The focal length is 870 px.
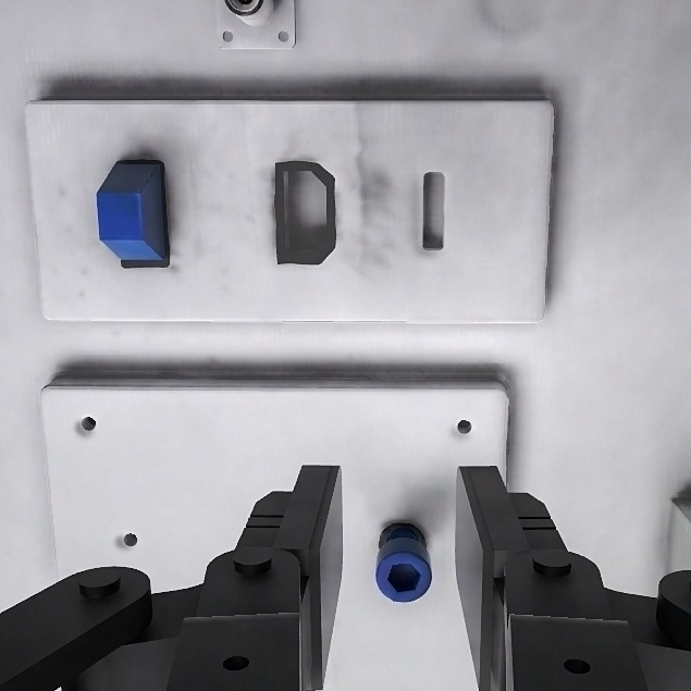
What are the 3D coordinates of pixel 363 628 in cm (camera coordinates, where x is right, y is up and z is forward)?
(0.5, -7.1, 21.8)

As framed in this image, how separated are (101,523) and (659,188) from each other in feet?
0.511

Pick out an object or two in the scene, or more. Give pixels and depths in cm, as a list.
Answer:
- blue block (124,218): 18.3 cm

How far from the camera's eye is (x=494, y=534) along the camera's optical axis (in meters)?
0.123

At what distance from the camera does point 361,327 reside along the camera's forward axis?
8.29 inches

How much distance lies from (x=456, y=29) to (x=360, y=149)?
0.034 meters

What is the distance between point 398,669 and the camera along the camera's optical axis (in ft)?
0.722

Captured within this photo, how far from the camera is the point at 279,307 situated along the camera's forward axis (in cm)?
20.2

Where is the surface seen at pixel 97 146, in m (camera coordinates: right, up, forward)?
(-0.055, 0.044, 0.197)

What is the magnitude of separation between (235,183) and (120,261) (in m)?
0.032

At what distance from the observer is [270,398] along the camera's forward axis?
20.7cm

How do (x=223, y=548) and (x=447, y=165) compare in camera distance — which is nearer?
(x=447, y=165)

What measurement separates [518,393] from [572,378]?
1.4cm

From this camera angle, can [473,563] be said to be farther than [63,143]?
No

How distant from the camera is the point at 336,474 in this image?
14.7 cm

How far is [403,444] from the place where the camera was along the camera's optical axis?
0.681 feet

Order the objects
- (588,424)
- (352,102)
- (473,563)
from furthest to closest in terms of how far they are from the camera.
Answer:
(588,424), (352,102), (473,563)

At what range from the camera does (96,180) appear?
0.651 feet
